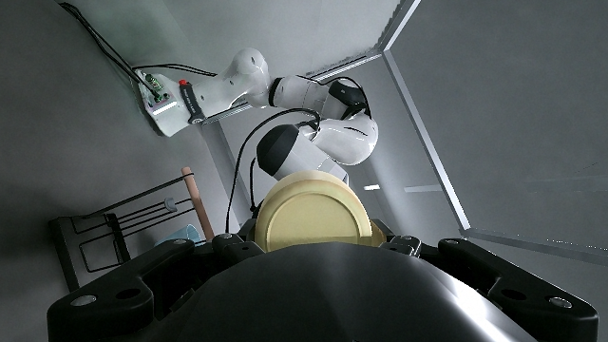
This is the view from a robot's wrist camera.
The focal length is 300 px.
1. I need to know which of the point at (169, 237) and the black cup holder at (70, 270) is farther from the camera.
the point at (169, 237)
2. Guess how far the point at (125, 268) is from the lens.
9.7 centimetres
3. camera to the point at (158, 316) distance pls
10.3 centimetres
4. Work out how far the point at (207, 0) is from the camera's viewpoint.
86.2 centimetres
5. What's the depth of the point at (86, 180) in this frame?
51.4 centimetres
6. Estimate the camera's range to the point at (382, 339).
2.4 centimetres
7. How far from the camera would you say the point at (363, 152) is?
69.7 centimetres
